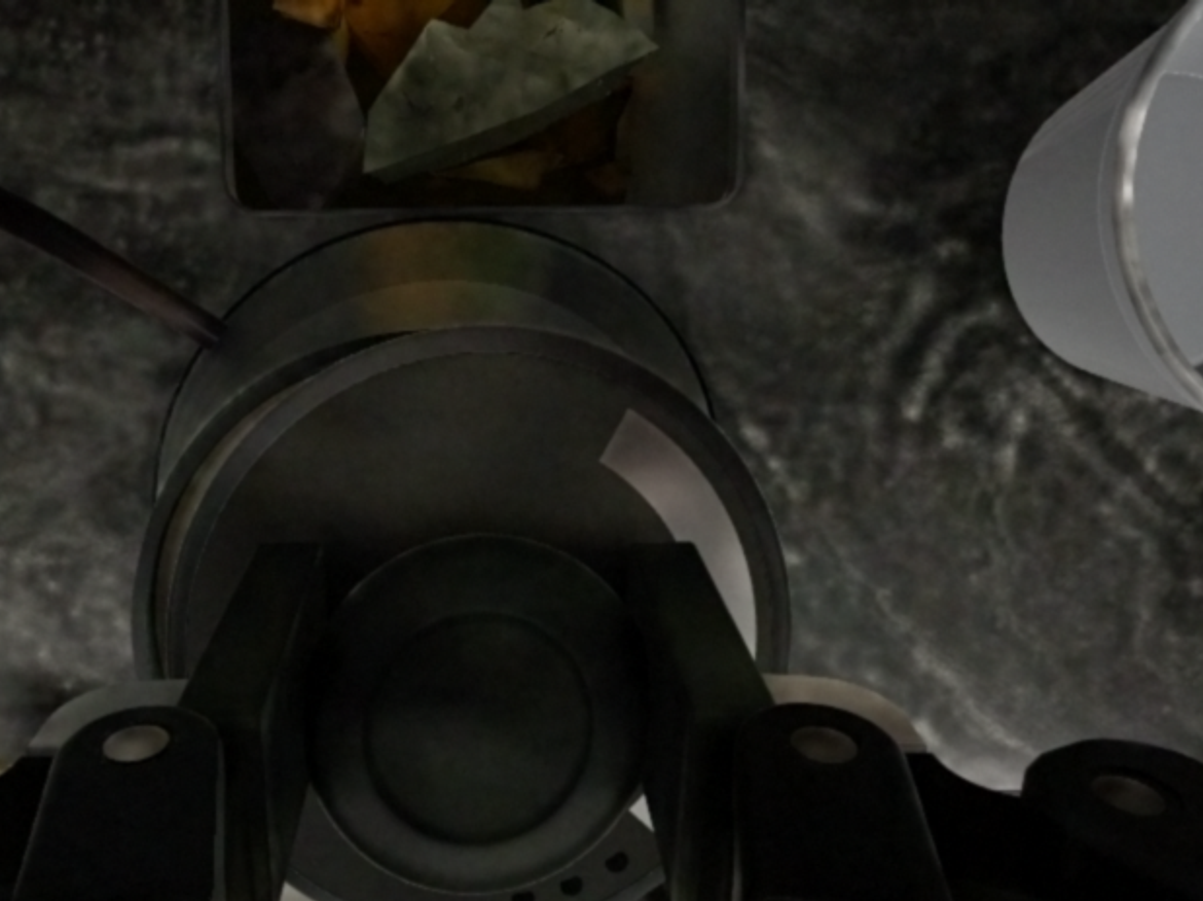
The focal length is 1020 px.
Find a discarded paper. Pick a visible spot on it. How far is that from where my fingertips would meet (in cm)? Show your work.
Where the fingertips would meet: at (475, 620), depth ≈ 12.0 cm
Discarded paper: at (444, 102), depth ≈ 45.5 cm
Forward = object depth - fingertip depth = 45.5 - 12.0 = 33.5 cm
Right of the fingertips ≈ -1.0 cm
Down from the fingertips ≈ -18.1 cm
Total distance = sqrt(forward^2 + right^2 + down^2) = sqrt(33.5^2 + (-1.0)^2 + (-18.1)^2) = 38.1 cm
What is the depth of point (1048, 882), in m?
0.066
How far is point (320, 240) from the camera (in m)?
0.294
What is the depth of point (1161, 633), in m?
0.308
